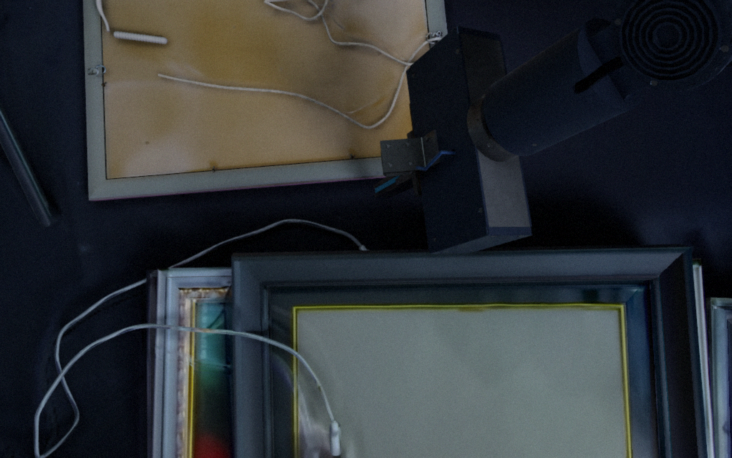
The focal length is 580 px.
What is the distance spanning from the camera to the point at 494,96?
387mm

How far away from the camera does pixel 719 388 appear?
553 mm

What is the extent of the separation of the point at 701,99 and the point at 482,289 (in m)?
0.330

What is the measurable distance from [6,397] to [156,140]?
11.92 inches

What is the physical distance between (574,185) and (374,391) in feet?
0.981

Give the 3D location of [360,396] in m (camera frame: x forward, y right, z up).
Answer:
(0.531, -0.005, -0.154)

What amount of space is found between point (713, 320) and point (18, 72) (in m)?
0.772

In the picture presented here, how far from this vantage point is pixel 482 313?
53.2cm

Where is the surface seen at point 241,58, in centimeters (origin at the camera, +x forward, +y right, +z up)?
(62.1, -13.3, 18.3)

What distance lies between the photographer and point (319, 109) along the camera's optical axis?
613mm

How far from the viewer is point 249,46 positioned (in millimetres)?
623

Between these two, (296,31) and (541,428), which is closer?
(541,428)

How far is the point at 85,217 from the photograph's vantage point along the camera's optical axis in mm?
621

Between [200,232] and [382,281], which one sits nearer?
[382,281]

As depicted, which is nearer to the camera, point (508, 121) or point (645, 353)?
point (508, 121)

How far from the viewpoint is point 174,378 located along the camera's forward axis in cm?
55.2

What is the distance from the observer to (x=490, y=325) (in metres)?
0.531
